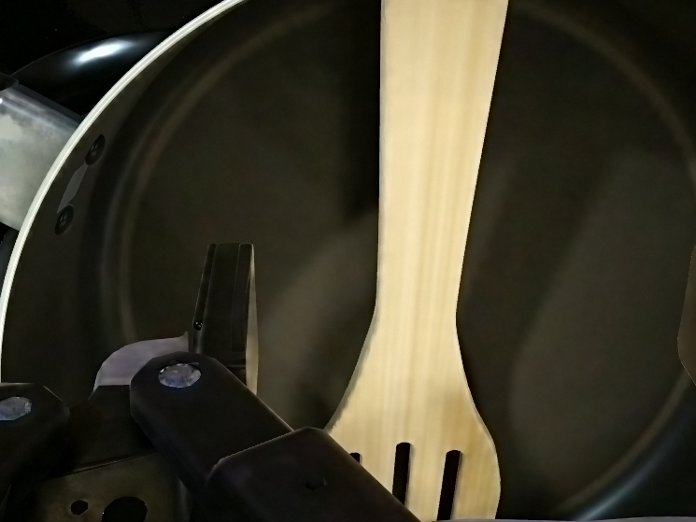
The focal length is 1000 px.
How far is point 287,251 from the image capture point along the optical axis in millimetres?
301

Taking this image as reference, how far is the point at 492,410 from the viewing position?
0.318 meters

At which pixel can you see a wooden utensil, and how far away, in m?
(427,119), 0.212 m

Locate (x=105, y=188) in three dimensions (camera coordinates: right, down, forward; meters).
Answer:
(-0.070, -0.021, 0.287)

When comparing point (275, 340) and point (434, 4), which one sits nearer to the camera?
point (434, 4)

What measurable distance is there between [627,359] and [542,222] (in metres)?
0.053

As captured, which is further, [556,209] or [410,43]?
[556,209]

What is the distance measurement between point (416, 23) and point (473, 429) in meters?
0.126

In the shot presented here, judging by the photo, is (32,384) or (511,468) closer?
(32,384)

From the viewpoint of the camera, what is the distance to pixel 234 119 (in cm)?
28.9

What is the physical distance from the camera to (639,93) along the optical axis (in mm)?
293

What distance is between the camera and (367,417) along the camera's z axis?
275 mm

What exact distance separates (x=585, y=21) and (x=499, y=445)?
5.27 inches

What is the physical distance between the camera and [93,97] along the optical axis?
307 millimetres

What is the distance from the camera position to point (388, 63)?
20.3 centimetres

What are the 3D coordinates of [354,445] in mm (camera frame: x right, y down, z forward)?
(2, 52, 282)

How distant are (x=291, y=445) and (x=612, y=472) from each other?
253 mm

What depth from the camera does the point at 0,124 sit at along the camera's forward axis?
225 millimetres
